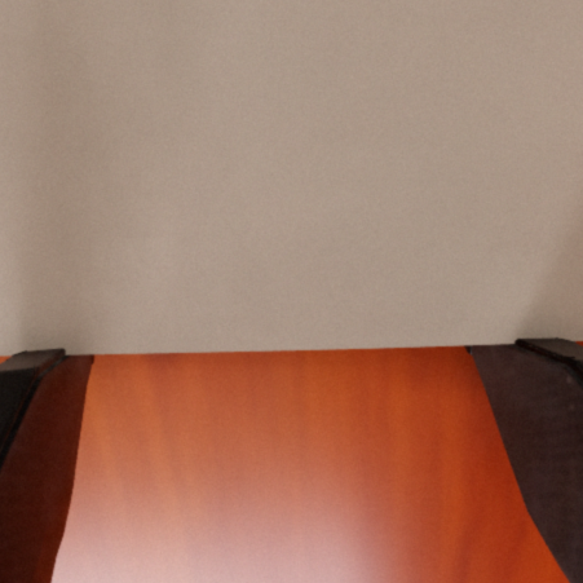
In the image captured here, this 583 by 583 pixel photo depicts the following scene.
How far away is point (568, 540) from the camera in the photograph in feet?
0.27

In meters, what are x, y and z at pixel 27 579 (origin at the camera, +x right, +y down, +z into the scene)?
(-0.030, 0.033, 0.066)

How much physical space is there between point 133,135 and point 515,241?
0.06 metres

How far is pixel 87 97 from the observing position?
7.4 cm

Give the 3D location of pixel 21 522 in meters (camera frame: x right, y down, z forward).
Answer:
(-0.031, 0.026, 0.065)

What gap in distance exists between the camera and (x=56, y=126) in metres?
0.07

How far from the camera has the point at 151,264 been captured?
8.5 centimetres

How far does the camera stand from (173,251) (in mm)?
84

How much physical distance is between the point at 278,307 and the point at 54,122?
4.1 centimetres

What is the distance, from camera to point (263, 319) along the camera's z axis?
9.0 centimetres

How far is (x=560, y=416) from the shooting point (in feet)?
0.27

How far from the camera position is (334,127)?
0.260 feet

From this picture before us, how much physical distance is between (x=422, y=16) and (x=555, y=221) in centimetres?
3.5

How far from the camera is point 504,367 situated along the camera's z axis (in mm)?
98

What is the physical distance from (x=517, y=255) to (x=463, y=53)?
30 millimetres

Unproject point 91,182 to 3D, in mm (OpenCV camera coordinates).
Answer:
(-27, -15, 79)
